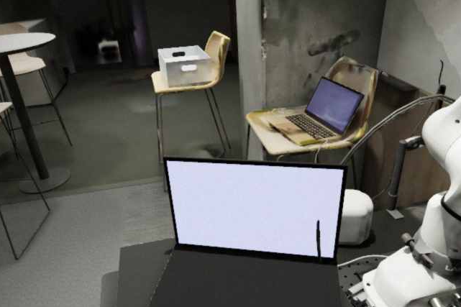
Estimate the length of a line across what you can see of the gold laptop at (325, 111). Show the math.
Actual size ≈ 35.0 cm
Edge pixels: (290, 139), (354, 89)
Size in pixels = √((354 - 290)² + (139 - 89)²) = 81 px
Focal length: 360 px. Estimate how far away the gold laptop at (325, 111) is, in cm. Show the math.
Distance from the camera = focal length × actual size / size in pixels = 360 × 35.0 / 81 = 155.6 cm
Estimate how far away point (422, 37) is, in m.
1.543
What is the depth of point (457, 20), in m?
1.348
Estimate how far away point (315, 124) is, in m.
1.643
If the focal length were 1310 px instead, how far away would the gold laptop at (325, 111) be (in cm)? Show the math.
Distance from the camera = focal length × actual size / size in pixels = 1310 × 35.0 / 81 = 566.0 cm
